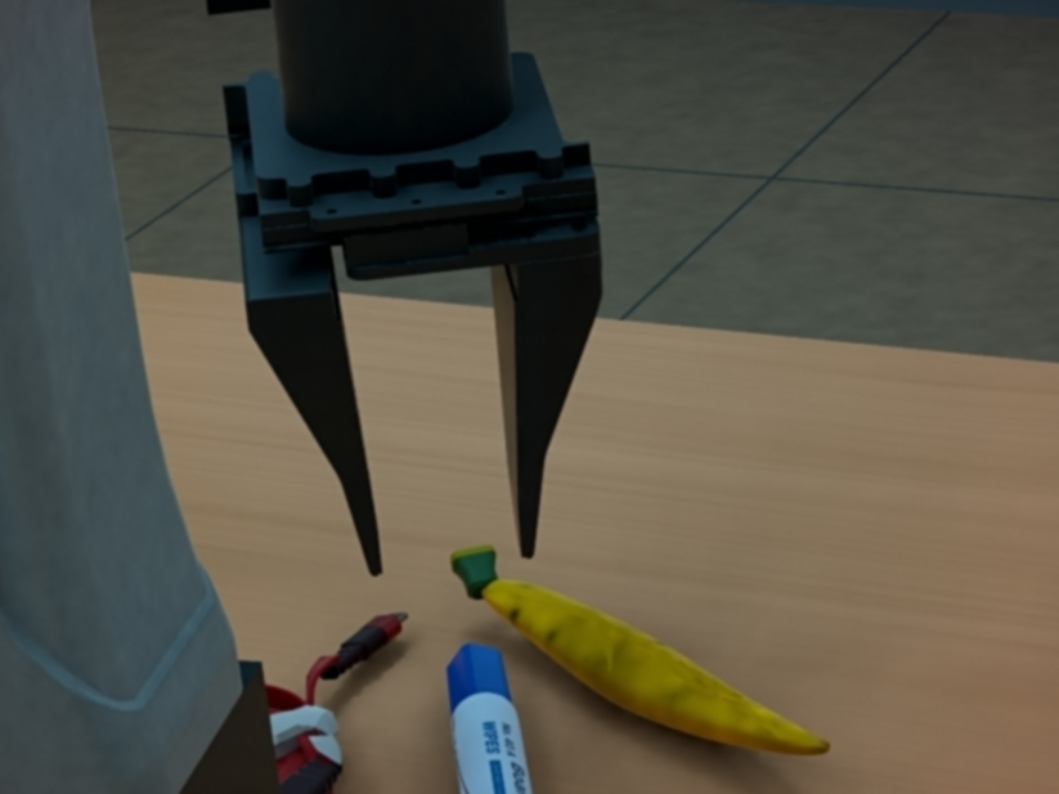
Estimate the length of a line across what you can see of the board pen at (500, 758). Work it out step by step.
True size ≈ 1.8 cm
Edges: (457, 765), (524, 755)
Size in the image = √((524 − 457)² + (765 − 755)²) = 68 px
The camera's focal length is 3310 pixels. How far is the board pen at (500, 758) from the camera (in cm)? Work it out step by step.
Distance from the camera = focal length × true size / size in the image = 3310 × 1.8 / 68 = 87.6 cm
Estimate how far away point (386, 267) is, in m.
0.779
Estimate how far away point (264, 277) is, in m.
0.790
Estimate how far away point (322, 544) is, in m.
1.022
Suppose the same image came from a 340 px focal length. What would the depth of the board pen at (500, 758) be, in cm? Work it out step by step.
Distance from the camera = focal length × true size / size in the image = 340 × 1.8 / 68 = 9.0 cm
